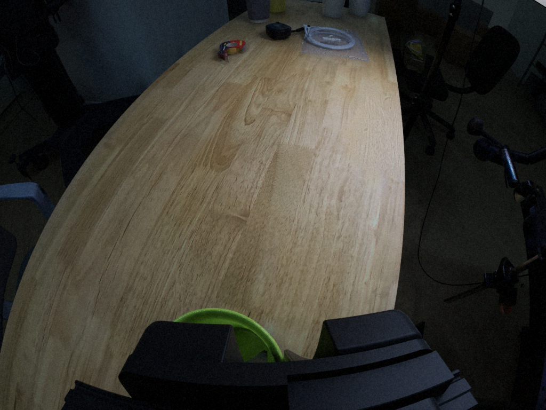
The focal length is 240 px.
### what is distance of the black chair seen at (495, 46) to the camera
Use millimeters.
It's about 720 millimeters away.

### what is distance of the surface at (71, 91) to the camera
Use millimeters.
It's about 1110 millimeters away.

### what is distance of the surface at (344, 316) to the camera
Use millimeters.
It's about 226 millimeters away.

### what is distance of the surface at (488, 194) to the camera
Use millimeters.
It's about 1127 millimeters away.

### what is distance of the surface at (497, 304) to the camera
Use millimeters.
It's about 802 millimeters away.

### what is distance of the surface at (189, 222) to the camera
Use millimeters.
It's about 279 millimeters away.

